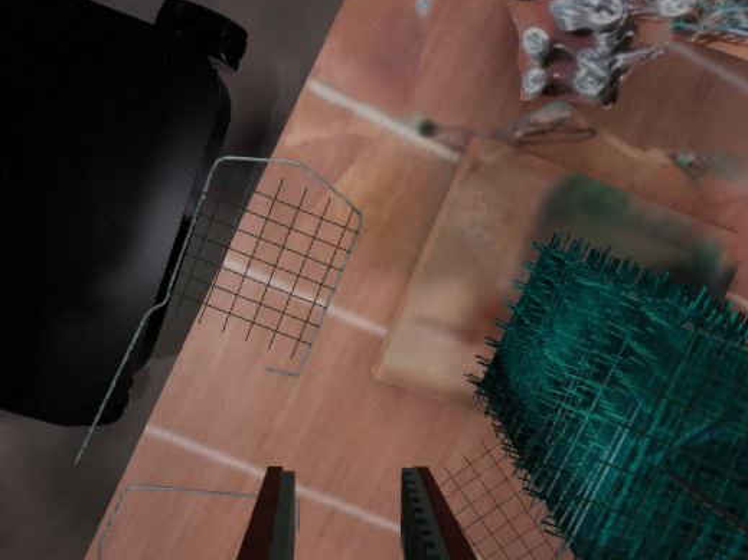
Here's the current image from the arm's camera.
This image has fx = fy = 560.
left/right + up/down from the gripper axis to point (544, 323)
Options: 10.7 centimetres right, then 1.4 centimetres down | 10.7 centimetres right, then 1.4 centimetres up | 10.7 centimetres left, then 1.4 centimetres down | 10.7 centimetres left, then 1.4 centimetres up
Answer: 10.7 centimetres right, then 1.4 centimetres up
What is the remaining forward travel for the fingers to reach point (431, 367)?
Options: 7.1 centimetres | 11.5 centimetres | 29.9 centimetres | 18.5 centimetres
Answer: 18.5 centimetres
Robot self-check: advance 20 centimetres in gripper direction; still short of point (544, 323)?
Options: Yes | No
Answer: No
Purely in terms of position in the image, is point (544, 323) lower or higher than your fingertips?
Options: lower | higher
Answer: higher
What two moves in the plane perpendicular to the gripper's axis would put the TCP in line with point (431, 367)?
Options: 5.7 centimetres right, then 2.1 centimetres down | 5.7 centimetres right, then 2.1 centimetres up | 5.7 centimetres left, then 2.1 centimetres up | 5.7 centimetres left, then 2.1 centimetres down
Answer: 5.7 centimetres right, then 2.1 centimetres down
